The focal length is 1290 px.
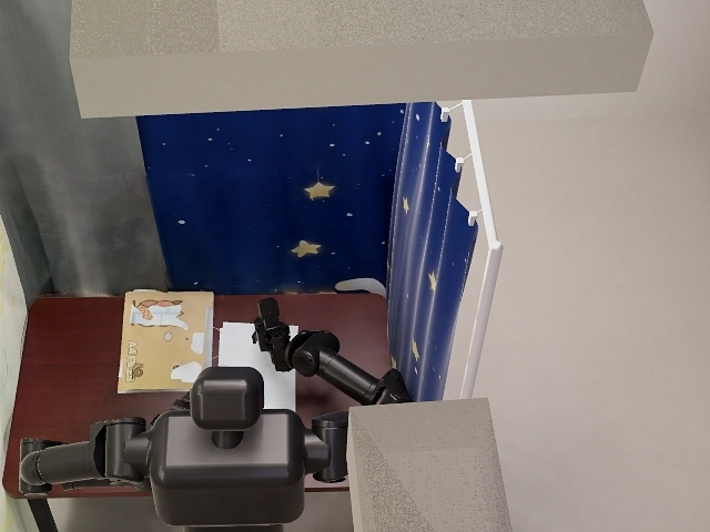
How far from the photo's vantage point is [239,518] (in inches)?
112.76

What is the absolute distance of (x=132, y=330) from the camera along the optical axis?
137.70 inches

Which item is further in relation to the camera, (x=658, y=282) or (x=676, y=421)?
(x=658, y=282)

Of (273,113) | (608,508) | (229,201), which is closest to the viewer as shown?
(273,113)

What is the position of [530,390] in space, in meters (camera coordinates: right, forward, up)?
(0.588, 4.299, -0.417)

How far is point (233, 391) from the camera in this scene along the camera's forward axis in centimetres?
270.7

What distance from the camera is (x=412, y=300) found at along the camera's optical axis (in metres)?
2.949

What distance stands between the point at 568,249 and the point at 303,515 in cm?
141.3

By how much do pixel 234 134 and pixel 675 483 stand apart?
196.0 cm

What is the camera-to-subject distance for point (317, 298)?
3.592m

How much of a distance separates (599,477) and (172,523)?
67.98 inches

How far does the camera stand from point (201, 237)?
3378 mm

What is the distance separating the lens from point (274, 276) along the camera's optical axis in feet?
11.553

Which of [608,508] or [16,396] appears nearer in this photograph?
[16,396]

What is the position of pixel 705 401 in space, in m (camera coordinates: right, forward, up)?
(1.170, 4.297, -0.454)

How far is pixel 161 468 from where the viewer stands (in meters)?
2.756

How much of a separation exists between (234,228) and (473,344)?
3.563ft

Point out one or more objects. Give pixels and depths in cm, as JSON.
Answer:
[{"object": "tan folder", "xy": [151, 353], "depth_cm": 345.5}]
